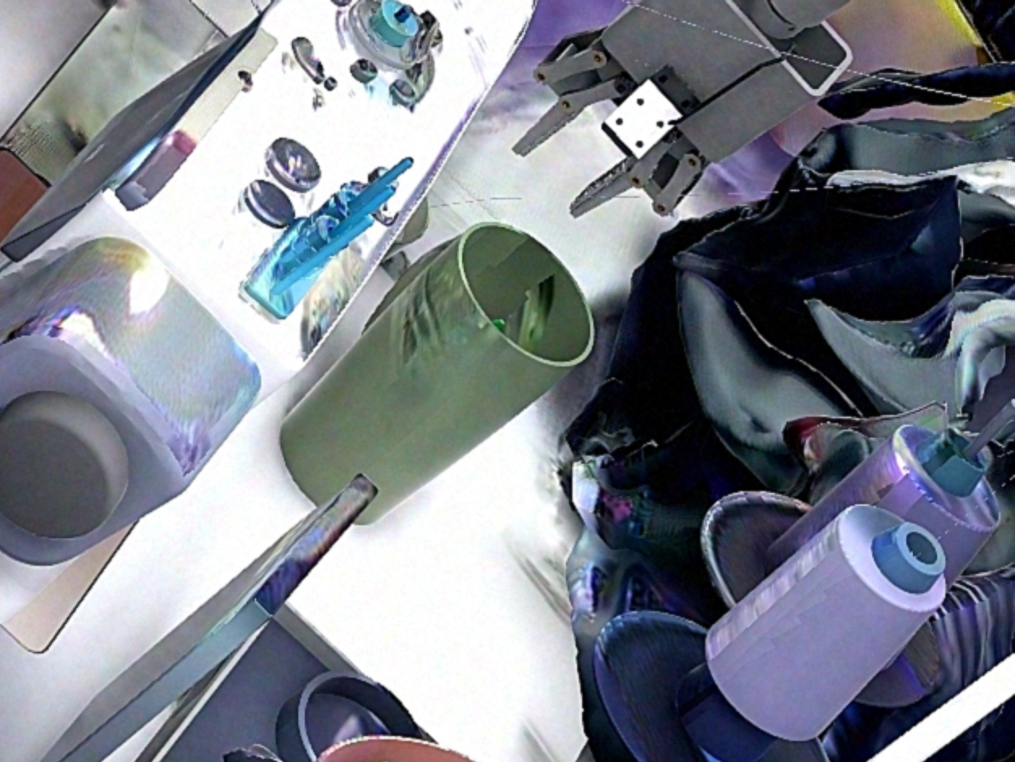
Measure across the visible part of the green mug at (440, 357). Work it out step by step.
Actual size ≈ 18.3 cm
Opposite edges: (292, 477), (560, 262)
Size in the image = √((560 - 292)² + (477 - 262)²) = 344 px
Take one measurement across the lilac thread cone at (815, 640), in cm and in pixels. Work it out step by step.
Actual size ≈ 6.5 cm
Opposite edges: (760, 585), (862, 687)
Size in the image = √((862 - 760)² + (687 - 585)²) = 144 px
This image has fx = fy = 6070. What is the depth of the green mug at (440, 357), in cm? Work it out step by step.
Distance = focal length × actual size / size in the image = 6070 × 18.3 / 344 = 322.9 cm
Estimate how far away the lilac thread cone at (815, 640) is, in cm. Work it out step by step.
Distance = focal length × actual size / size in the image = 6070 × 6.5 / 144 = 274.0 cm
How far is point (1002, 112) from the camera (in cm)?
343.2
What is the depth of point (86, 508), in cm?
281.3
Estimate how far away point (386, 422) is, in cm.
318.6
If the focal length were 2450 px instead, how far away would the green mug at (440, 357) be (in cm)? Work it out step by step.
Distance = focal length × actual size / size in the image = 2450 × 18.3 / 344 = 130.3 cm
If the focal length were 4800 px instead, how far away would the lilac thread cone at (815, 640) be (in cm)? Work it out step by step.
Distance = focal length × actual size / size in the image = 4800 × 6.5 / 144 = 216.7 cm
